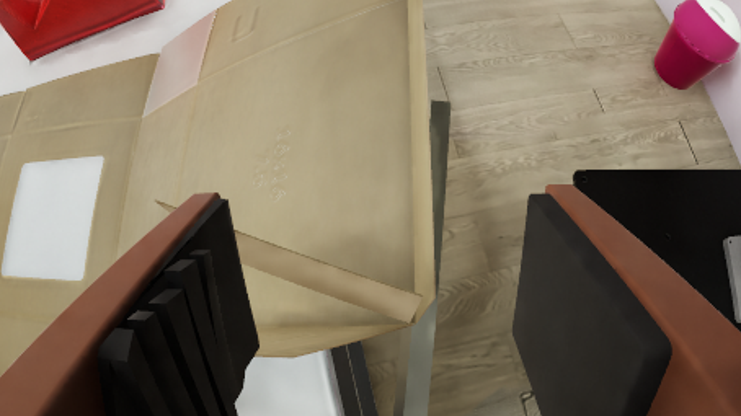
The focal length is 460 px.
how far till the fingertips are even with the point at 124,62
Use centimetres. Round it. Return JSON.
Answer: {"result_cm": 31}
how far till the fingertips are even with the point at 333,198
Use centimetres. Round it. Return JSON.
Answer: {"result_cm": 13}
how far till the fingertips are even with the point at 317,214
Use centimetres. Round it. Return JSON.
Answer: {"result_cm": 13}
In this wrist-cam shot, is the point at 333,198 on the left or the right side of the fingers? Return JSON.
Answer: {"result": "left"}
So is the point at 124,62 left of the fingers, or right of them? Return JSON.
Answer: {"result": "left"}
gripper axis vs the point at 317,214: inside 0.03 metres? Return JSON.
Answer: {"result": false}
